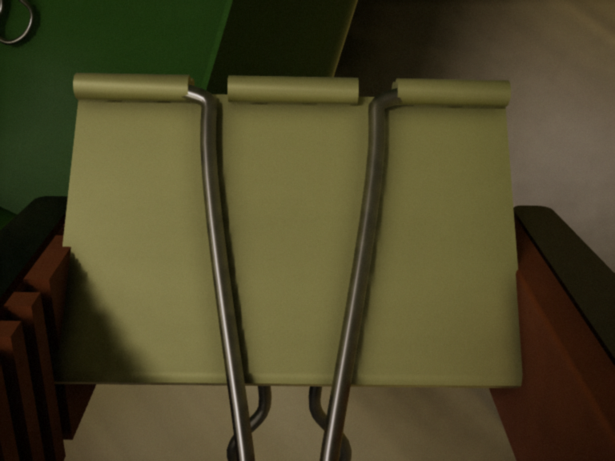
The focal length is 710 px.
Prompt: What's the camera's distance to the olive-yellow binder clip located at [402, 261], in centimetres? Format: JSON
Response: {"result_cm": 6.1}

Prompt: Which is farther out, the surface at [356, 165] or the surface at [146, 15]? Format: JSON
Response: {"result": "surface at [146, 15]"}

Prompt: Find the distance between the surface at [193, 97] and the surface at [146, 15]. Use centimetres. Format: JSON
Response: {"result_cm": 13.6}

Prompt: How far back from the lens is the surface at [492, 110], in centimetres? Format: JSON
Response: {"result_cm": 6.5}

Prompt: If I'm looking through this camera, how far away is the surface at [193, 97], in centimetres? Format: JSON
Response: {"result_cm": 6.3}

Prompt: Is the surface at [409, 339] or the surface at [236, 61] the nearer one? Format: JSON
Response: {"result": "surface at [409, 339]"}

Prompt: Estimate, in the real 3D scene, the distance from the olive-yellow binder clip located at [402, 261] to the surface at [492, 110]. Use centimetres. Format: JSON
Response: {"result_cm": 1.7}

